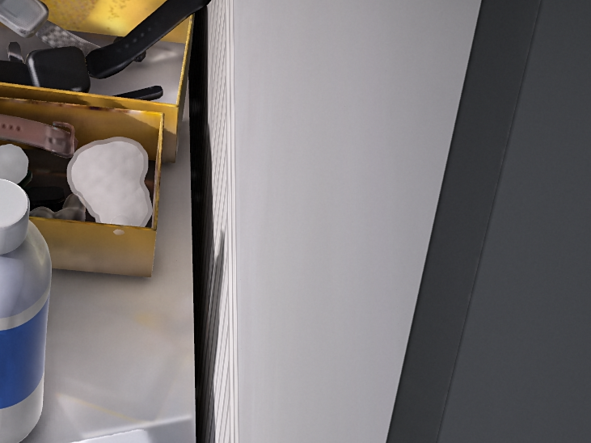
For this image, determine the depth of the white rounded blob at [104, 180]. Roughly 1.9m from the viewpoint.
Tell me how far into the scene the point at [90, 438] sits, measured from the camera. Roughly 1.8m from the viewpoint.
Find how much deeper the black smartwatch at [105, 63] is than the point at [558, 78] in this image. by 1.1m
Guess how far the white bottle at [2, 331] is from the lens. It's 1.7m away.
Which sits closer to the camera, the point at [314, 360] or the point at [256, 109], in this frame? Going with the point at [314, 360].
In this picture, how far from the camera is the silver digital watch at [10, 13]? Its depth is about 2.0m.
Now determine: the point at [412, 367] or the point at [44, 159], which is farther from the camera? The point at [44, 159] is the more distant one.
Tell me the distance between the camera and the point at [197, 307]. Close to 2.1m.
